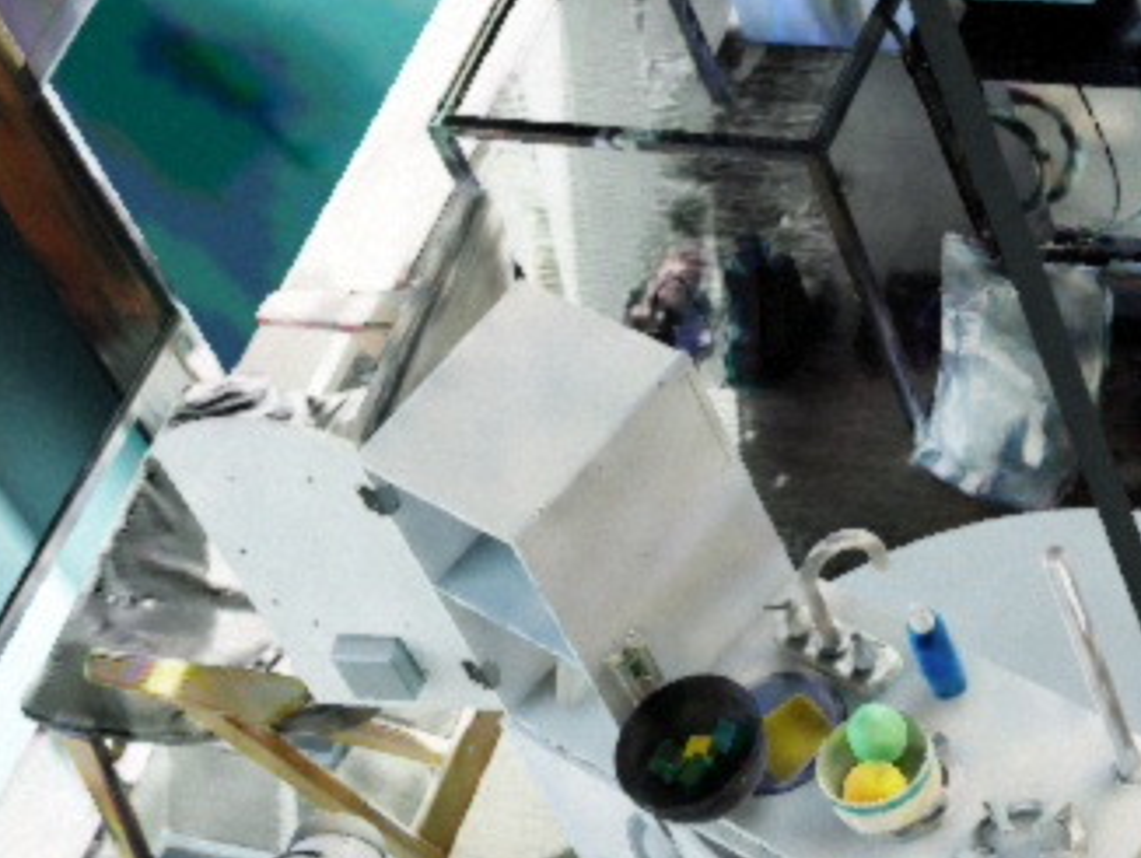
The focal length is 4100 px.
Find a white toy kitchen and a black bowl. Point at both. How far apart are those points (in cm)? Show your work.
White toy kitchen: at (516, 530), depth ~ 423.4 cm
Black bowl: at (701, 695), depth ~ 444.4 cm
Gap in the image plane ~ 25.7 cm
Depth gap = 444.4 - 423.4 = 21.0 cm
Distance = sqrt(gap in the image plane**2 + depth gap**2) = sqrt(25.7**2 + 21.0**2) = 33.2 cm
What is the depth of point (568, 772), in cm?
469.2
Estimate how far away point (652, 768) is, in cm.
443.9
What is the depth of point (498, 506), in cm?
426.2
